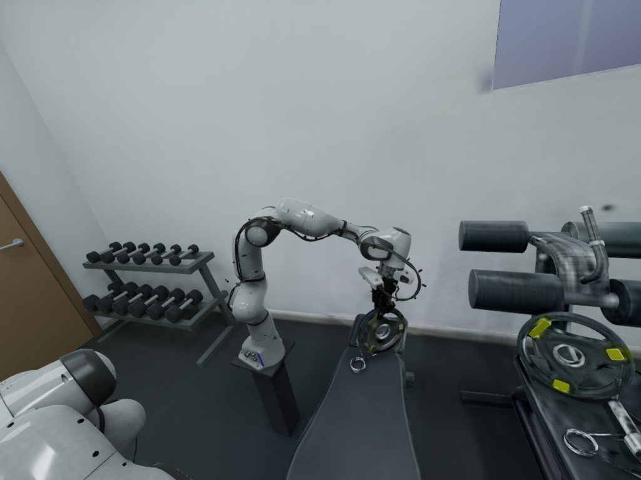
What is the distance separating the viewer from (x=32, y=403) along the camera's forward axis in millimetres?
354

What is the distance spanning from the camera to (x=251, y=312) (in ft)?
3.154

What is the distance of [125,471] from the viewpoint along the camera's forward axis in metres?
0.327

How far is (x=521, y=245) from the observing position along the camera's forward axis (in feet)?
3.595

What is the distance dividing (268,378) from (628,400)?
4.087ft

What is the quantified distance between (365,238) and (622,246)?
3.256ft

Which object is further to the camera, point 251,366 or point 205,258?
point 205,258

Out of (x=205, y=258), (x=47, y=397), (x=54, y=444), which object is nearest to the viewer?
(x=54, y=444)

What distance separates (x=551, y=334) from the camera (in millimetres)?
818

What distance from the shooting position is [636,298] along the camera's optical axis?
29.79 inches

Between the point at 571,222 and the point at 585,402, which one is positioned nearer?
the point at 585,402

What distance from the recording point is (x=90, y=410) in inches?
16.04

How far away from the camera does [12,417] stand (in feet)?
1.101

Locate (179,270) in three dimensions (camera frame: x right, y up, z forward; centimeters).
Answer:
(-98.1, -21.2, 180.2)

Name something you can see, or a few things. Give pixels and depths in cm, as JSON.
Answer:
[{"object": "gym equipment", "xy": [633, 437], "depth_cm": 64.6}, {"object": "spring clip", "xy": [569, 445], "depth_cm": 68.3}, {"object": "weight plate", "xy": [392, 325], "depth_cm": 103.1}]

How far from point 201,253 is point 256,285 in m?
1.128

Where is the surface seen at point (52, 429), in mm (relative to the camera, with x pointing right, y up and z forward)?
(-318, -225, 307)

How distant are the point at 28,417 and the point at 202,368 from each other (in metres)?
1.802
